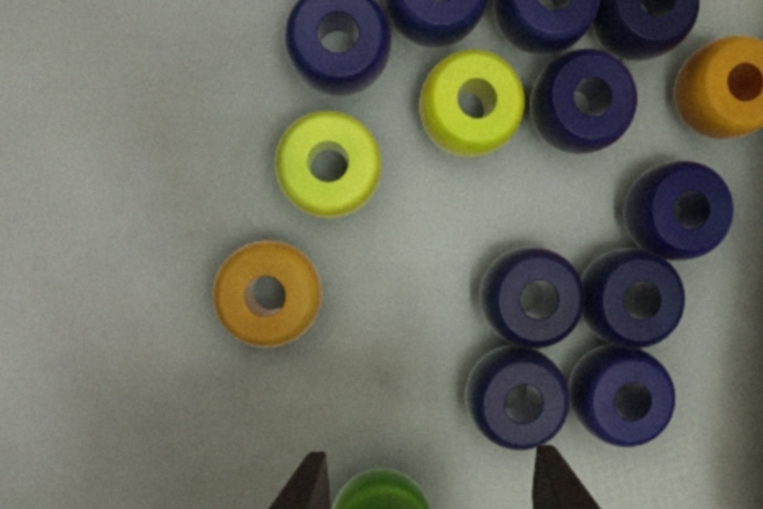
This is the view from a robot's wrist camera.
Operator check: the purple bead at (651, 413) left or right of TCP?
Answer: right
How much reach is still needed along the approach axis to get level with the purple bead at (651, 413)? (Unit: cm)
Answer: 5.2 cm
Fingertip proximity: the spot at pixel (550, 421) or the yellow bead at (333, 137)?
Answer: the spot at pixel (550, 421)
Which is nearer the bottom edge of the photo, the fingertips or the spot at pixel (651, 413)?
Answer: the fingertips
